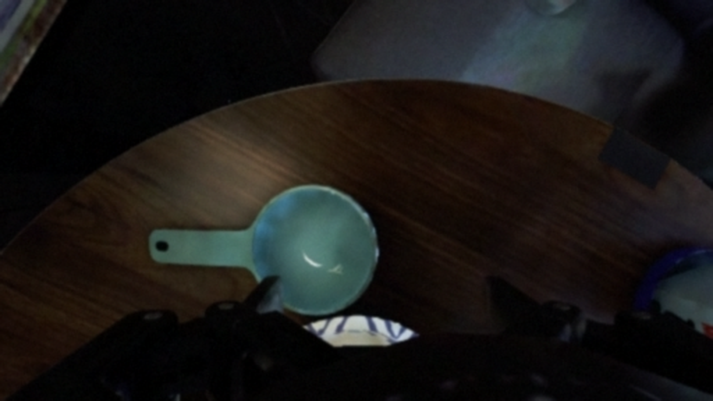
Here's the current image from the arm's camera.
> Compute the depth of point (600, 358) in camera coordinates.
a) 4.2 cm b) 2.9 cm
b
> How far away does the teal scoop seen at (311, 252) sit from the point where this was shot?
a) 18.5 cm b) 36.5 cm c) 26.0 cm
c
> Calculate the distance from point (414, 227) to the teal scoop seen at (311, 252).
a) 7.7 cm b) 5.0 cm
a
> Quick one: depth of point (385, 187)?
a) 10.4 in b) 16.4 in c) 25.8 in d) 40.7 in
a
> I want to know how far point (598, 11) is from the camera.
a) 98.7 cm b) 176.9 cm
a
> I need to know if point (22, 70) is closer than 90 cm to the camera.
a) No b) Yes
b
